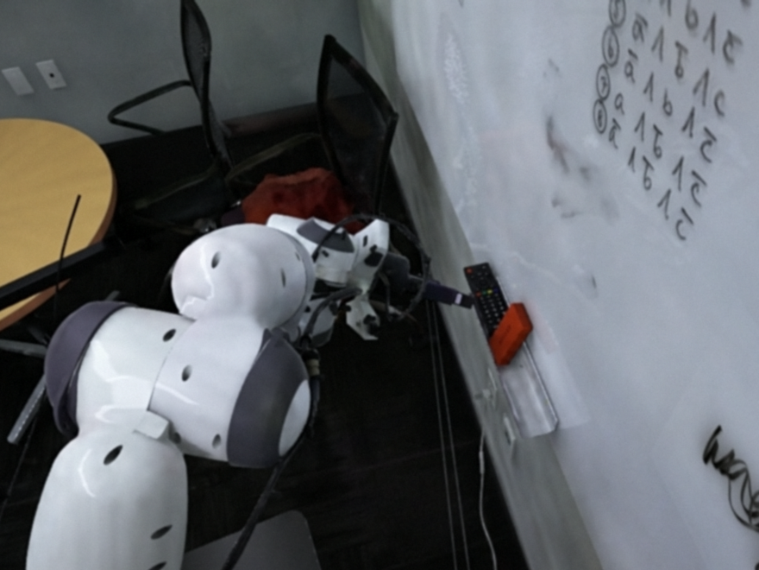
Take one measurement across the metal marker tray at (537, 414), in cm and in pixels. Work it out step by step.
Actual size ≈ 6.4 cm
Opposite edges: (497, 372), (532, 359)
Apparent size = √((532 - 497)² + (372 - 359)²) = 37 px
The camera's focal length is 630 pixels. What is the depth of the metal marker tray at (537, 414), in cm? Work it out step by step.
Depth = focal length · actual size / apparent size = 630 · 6.4 / 37 = 109.0 cm
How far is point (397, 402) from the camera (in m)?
2.12
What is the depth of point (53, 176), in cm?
179.1
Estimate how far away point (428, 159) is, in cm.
180.0
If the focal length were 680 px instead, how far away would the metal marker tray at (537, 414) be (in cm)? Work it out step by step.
Depth = focal length · actual size / apparent size = 680 · 6.4 / 37 = 117.6 cm
